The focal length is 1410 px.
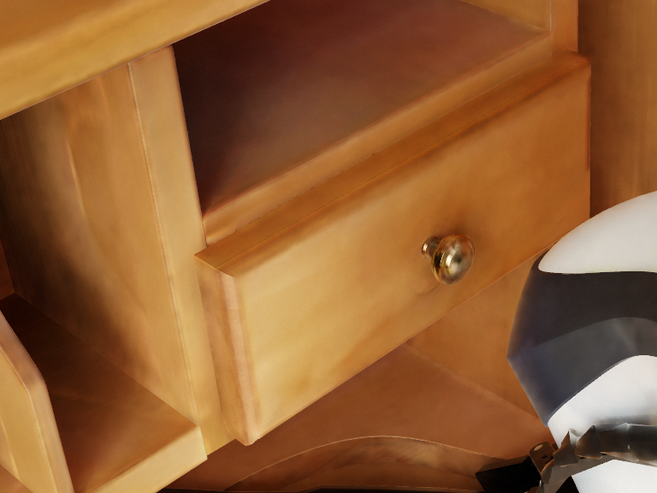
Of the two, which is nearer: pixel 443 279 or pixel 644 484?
pixel 644 484

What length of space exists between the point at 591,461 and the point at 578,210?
0.266 metres

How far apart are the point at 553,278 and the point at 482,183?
0.606 ft

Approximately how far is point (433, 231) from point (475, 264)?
0.037 meters

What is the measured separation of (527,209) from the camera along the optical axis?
62.0 centimetres

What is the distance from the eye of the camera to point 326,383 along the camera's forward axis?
56.7 cm

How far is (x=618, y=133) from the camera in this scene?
0.767 metres

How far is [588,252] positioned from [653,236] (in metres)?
0.022

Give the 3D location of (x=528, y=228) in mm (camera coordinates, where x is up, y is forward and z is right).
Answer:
(8, 626, 89)

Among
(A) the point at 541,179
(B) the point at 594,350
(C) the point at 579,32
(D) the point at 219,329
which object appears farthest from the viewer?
(C) the point at 579,32

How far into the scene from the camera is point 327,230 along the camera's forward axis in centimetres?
53.5

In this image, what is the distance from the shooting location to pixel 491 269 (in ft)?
2.027

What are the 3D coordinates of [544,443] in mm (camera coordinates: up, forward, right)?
(-96, 689, 106)

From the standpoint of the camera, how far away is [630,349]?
0.373 m

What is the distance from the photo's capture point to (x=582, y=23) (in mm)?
751

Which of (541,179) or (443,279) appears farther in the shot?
(541,179)

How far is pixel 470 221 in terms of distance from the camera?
0.595 meters
